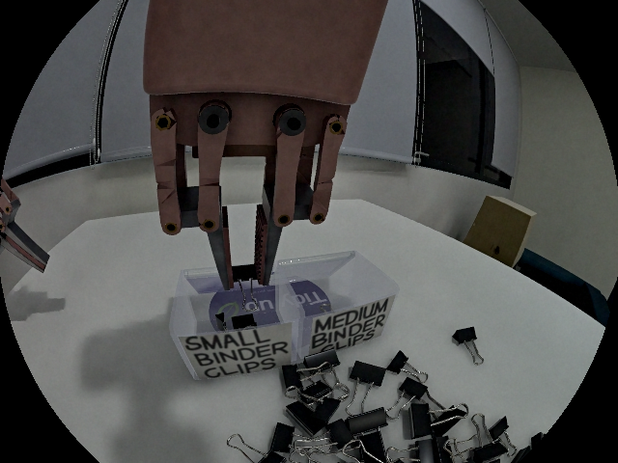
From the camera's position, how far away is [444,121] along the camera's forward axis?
955 mm

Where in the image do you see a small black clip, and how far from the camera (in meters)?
(250, 273), 0.149 meters

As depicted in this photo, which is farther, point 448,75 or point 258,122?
point 448,75

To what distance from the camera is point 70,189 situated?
0.327 meters

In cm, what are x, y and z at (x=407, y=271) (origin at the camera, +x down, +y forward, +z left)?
(5.8, 28.8, -14.3)

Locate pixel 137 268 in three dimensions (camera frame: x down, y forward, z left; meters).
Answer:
(0.052, 0.232, 0.241)

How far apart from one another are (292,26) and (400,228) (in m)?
0.486

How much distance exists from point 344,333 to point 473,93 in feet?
5.981

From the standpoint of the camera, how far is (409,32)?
21.73 inches

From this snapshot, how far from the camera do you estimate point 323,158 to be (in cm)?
8.7

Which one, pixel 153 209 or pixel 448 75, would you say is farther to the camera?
pixel 448 75

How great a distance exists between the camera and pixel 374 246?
1.201 feet

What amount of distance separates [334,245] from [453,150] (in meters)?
1.239

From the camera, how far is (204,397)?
0.104m

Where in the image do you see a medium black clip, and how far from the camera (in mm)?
(366, 422), 92 mm

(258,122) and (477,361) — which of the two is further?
(477,361)

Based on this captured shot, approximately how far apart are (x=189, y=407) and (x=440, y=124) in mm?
1388

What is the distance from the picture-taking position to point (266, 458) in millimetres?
69

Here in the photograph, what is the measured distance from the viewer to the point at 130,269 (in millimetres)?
226
